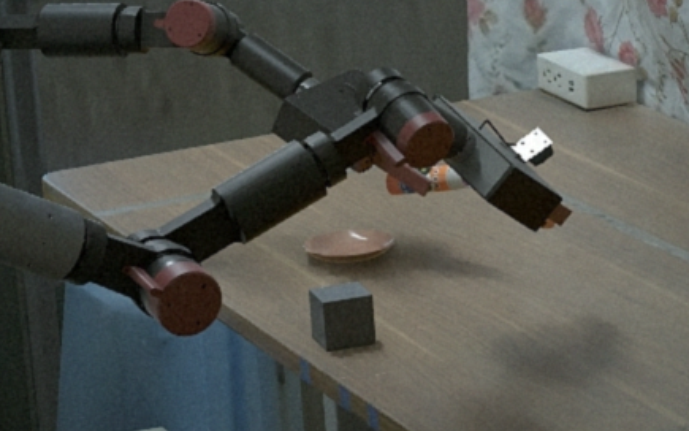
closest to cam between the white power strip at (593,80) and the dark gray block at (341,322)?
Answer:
The dark gray block.
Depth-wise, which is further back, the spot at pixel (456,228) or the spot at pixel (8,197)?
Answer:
The spot at pixel (456,228).
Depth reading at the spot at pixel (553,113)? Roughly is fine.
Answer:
4.4 m.
